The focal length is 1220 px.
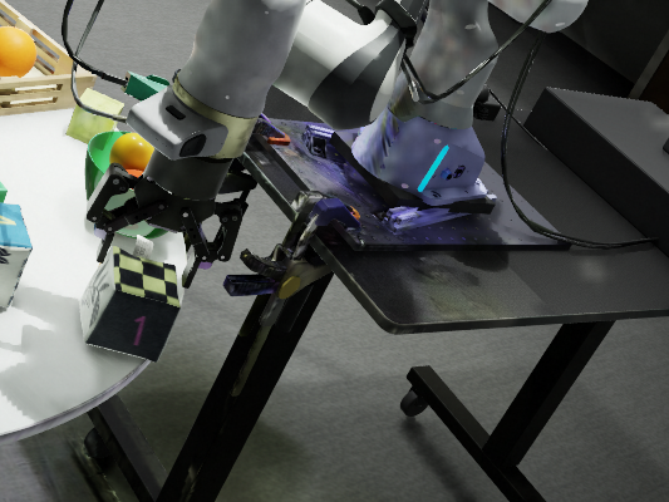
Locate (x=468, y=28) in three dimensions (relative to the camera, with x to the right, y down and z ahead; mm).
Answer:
(180, -299, 1640)

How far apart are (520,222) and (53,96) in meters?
0.72

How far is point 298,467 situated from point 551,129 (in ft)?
2.80

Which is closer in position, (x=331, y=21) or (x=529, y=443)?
(x=331, y=21)

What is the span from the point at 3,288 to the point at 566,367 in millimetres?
1446

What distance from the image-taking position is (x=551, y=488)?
2842 millimetres

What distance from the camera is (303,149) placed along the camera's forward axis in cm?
176.7

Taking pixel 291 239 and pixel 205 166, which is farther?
pixel 291 239

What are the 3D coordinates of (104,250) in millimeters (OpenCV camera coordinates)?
(-231, -1, 1238)

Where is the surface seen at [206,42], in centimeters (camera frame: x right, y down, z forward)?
(-11.7, -19.1, 111.9)

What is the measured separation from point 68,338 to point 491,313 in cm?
60.1

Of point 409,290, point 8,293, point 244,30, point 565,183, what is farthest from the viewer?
point 565,183

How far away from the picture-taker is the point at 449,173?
1.72 meters

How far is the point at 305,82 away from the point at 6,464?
1.23m

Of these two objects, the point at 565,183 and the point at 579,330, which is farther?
the point at 579,330

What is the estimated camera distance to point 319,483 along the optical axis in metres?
2.48

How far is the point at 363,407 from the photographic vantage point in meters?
2.79

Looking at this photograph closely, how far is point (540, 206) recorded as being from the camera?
2.01 metres

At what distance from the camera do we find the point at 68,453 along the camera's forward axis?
88.10 inches

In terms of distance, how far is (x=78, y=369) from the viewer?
123.6cm

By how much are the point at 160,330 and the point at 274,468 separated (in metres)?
1.25

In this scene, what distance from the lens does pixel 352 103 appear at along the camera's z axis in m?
1.17

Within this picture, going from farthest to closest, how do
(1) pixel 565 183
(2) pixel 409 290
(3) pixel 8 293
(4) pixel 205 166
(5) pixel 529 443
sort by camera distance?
(5) pixel 529 443, (1) pixel 565 183, (2) pixel 409 290, (3) pixel 8 293, (4) pixel 205 166
